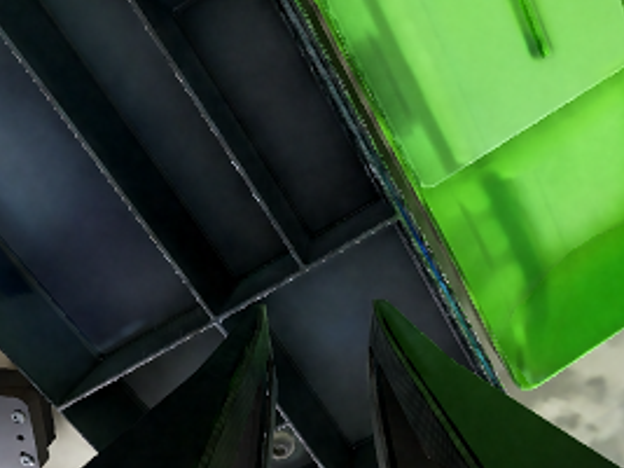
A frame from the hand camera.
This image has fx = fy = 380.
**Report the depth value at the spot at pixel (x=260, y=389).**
Around 0.089 meters.

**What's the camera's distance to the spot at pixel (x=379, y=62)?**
Its depth is about 0.183 meters.

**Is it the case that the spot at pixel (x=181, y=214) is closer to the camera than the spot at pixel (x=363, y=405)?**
Yes

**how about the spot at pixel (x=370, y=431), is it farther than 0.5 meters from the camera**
No

